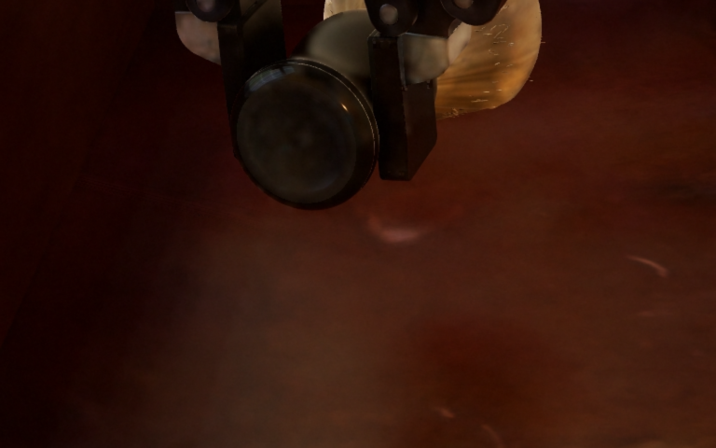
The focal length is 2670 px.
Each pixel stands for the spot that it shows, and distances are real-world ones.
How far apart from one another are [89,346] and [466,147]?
13.1cm

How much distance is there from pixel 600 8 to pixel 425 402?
0.681ft

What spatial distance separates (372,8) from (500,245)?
13.3 cm

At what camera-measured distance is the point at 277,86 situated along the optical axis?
2.009 feet

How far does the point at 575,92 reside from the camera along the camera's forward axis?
0.781m

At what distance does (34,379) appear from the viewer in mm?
687

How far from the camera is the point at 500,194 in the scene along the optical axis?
0.738 metres

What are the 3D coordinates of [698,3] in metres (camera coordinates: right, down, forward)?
(0.105, -0.068, 0.820)

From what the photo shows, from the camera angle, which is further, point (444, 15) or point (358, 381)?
point (358, 381)

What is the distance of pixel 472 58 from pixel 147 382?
0.382 ft

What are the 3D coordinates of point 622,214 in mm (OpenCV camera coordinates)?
(71, -3, 722)

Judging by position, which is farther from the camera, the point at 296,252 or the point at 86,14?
the point at 86,14

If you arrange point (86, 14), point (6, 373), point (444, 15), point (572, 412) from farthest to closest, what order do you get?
point (86, 14) > point (6, 373) > point (572, 412) > point (444, 15)

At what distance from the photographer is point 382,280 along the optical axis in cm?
70.8

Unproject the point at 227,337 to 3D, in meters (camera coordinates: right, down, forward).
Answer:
(-0.034, 0.029, 0.693)

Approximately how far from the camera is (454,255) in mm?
714

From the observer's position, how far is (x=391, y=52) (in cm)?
60.7

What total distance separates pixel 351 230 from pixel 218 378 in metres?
0.073

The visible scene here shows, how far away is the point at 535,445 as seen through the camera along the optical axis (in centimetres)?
63.8

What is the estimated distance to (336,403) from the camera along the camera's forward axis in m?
0.663

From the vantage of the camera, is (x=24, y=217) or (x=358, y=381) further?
(x=24, y=217)

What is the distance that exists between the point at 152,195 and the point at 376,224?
70 mm

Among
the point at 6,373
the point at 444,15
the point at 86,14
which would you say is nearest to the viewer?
the point at 444,15
